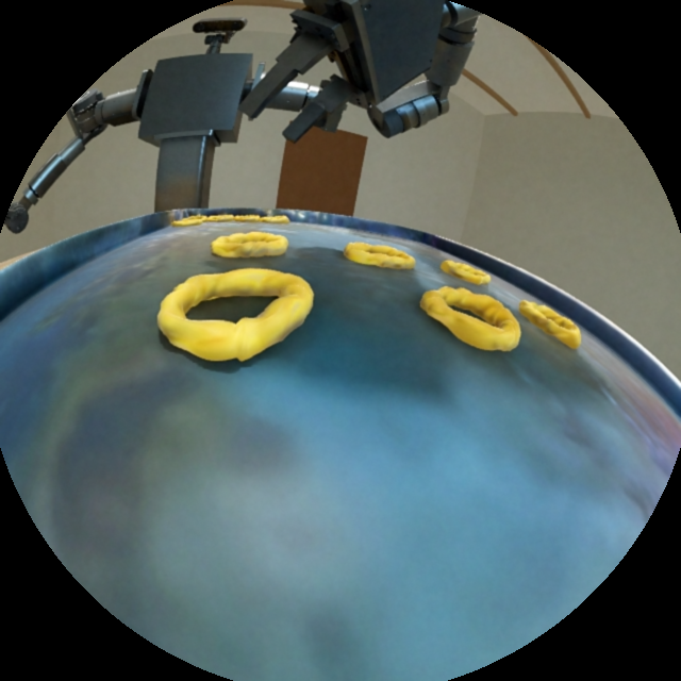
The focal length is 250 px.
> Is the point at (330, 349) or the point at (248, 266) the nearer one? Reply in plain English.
It looks like the point at (330, 349) is nearer.
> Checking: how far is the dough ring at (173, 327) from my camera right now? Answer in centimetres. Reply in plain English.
Somewhere near 5.6 cm.
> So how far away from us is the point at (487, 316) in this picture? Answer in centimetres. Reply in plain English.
Somewhere near 12.2 cm.
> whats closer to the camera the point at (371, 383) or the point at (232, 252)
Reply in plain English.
Pretty sure it's the point at (371, 383).
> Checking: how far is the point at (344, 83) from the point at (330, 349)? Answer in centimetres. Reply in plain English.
It's about 23.2 cm.
